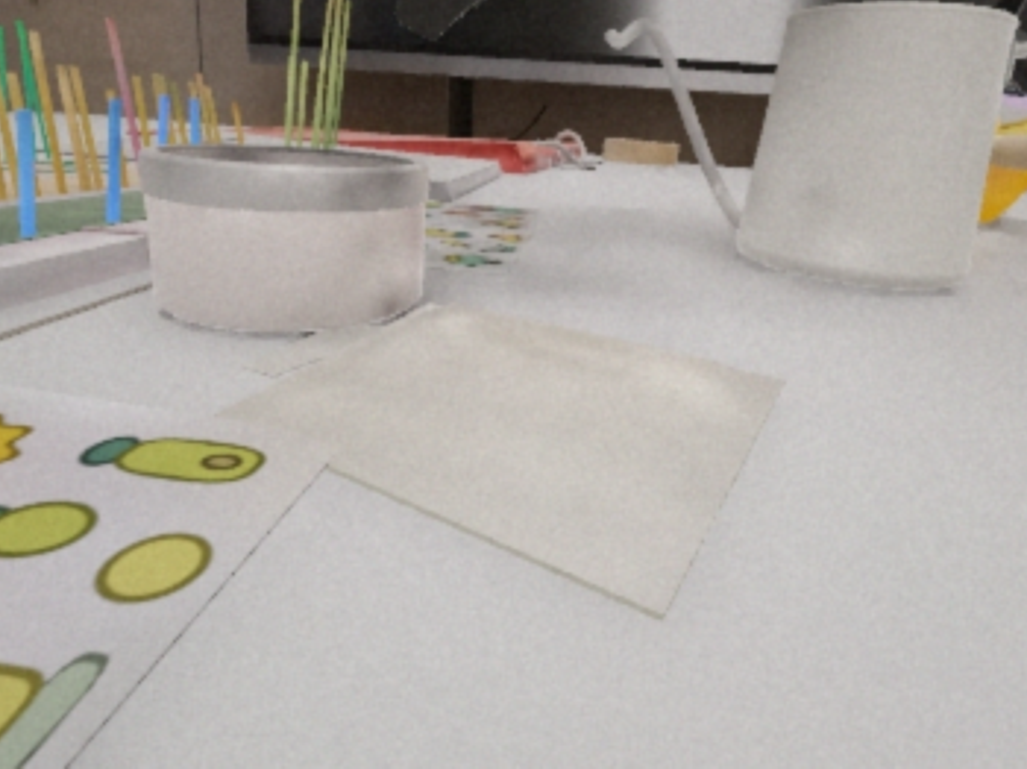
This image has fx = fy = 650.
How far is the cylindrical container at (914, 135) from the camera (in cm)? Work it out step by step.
True size ~ 8.9 cm
Endpoints: (909, 3), (921, 290)
Apparent size = sqrt((921 - 909)**2 + (290 - 3)**2) = 287 px
Depth = focal length * true size / apparent size = 650 * 8.9 / 287 = 20.2 cm
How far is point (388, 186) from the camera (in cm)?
13.4
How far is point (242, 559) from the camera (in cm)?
6.4
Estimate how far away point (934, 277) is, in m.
0.21
